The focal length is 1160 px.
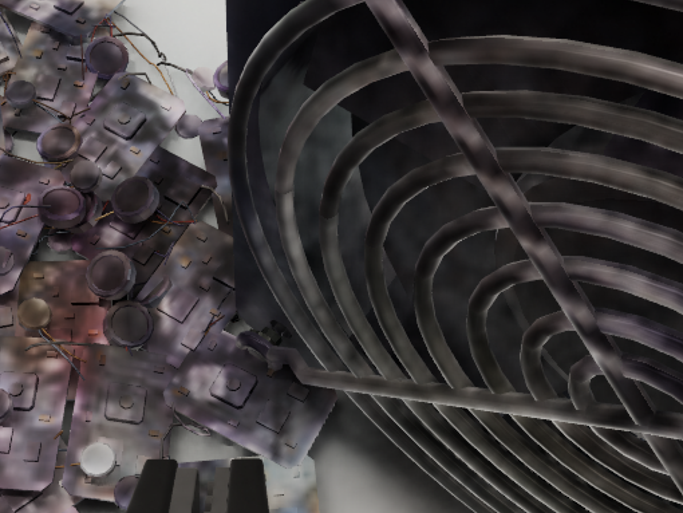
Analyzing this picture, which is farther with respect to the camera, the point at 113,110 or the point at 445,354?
the point at 113,110

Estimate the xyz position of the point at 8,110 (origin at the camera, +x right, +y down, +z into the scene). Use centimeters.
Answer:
(-6.0, -2.6, 20.6)

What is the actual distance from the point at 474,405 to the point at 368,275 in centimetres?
2.1

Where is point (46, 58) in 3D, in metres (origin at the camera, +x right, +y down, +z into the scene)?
(-0.054, -0.037, 0.212)

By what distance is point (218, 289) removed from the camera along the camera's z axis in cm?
19.1

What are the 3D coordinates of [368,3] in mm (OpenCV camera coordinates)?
(2, -21, 98)

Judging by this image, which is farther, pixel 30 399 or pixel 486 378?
pixel 30 399

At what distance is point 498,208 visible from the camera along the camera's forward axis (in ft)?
0.36

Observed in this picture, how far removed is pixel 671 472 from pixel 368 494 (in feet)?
0.21

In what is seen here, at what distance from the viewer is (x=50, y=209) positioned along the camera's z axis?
190mm

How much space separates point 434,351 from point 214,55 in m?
0.10

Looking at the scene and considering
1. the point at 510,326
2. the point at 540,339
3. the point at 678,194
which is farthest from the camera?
the point at 510,326

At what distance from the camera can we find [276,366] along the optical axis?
0.603 feet

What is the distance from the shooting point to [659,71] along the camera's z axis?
0.09m

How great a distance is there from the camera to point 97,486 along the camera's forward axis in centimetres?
17.3

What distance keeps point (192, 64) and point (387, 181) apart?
6.9cm

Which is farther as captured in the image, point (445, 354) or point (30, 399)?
point (30, 399)

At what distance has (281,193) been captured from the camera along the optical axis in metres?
0.13

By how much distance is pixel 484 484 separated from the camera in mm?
166

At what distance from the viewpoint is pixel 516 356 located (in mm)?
163

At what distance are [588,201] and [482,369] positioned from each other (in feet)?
0.09

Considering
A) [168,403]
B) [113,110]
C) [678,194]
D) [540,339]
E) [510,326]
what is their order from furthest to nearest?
[113,110] > [168,403] > [510,326] > [540,339] > [678,194]
